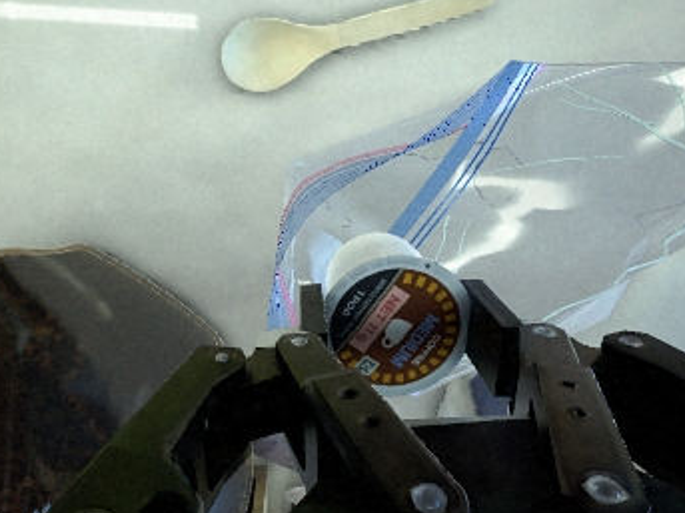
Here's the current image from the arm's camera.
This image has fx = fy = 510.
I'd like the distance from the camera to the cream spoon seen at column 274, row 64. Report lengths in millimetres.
280 mm or so.
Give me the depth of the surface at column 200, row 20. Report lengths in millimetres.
270 mm or so.
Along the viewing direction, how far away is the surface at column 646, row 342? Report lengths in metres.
Around 0.124 m.
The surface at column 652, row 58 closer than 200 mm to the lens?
No.
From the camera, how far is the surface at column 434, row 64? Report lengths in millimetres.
Depth: 287 mm.
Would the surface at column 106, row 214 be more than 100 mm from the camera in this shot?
Yes.
